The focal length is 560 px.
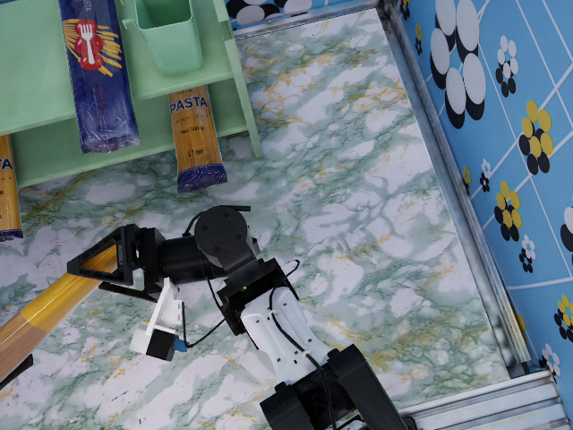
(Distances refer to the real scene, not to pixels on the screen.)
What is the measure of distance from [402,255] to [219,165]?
332mm

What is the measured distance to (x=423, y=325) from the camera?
0.873m

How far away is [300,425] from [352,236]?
0.519 m

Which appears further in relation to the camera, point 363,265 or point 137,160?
point 137,160

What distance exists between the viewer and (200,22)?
2.423ft

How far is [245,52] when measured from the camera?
1044mm

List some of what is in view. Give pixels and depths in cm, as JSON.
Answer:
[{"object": "green container", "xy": [174, 32], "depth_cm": 62.8}, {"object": "blue pasta bag", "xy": [100, 90], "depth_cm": 66.8}]

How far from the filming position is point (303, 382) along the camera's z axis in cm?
45.8

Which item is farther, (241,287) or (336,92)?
(336,92)

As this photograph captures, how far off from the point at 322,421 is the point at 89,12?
0.564 meters

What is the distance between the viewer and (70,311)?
674 mm

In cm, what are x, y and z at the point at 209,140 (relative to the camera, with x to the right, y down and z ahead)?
(-11.3, -10.9, 81.6)

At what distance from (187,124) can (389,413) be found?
1.753 ft

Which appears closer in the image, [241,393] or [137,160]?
[241,393]

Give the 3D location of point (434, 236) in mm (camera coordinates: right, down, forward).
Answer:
(243, 36, 917)

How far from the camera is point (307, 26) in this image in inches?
41.57

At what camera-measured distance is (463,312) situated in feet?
2.876

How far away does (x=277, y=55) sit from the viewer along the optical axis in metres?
1.039
